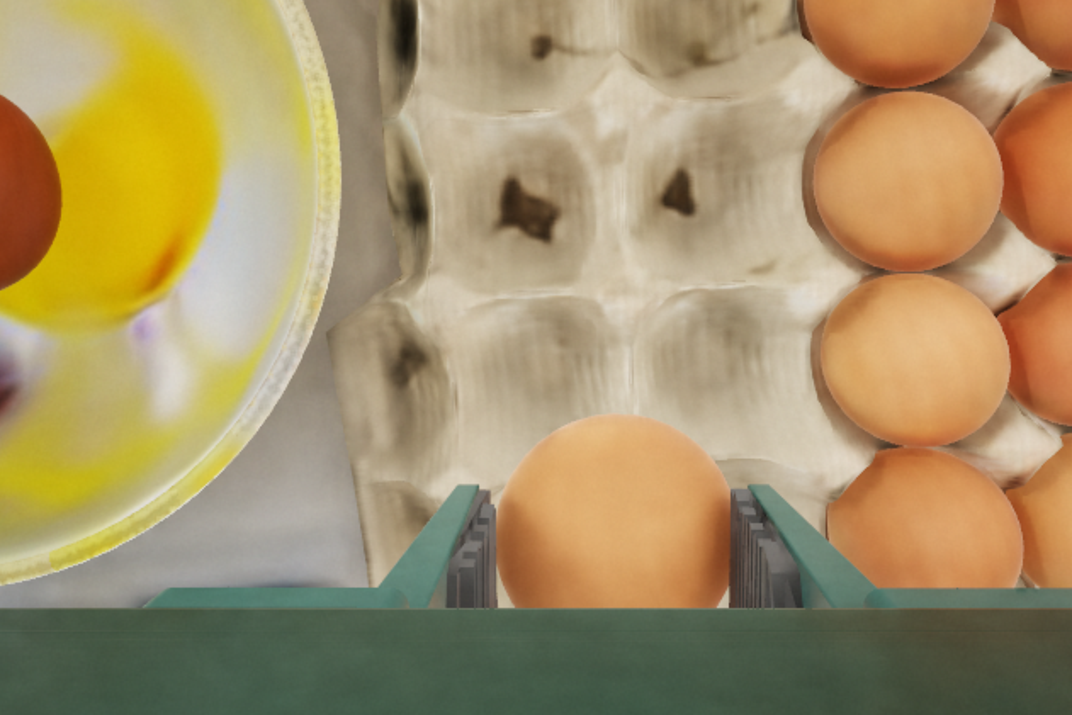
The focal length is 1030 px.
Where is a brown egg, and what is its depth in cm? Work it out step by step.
Position in the image: (926, 389)
Opposite edges: (820, 360), (1008, 360)
Size in pixels = 1008 − 820 = 188 px
Actual size ≈ 4.7 cm
Depth = focal length × actual size / size in pixels = 1030 × 4.7 / 188 = 25.8 cm
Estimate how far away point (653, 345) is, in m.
0.29
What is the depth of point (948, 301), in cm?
25.7
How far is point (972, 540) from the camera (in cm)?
25.2
